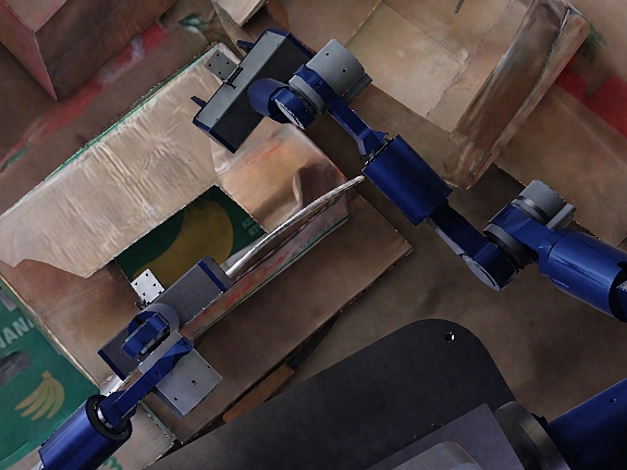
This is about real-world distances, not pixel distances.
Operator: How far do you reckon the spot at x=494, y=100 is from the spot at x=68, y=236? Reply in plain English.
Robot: The actual distance between the spot at x=494, y=100 and the spot at x=68, y=236 is close to 0.57 m.
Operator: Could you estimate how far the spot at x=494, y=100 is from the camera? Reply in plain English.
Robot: The camera depth at the spot at x=494, y=100 is 2.03 m.
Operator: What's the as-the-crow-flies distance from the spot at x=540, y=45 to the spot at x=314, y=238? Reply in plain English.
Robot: Measured point to point, the spot at x=540, y=45 and the spot at x=314, y=238 are 0.41 m apart.
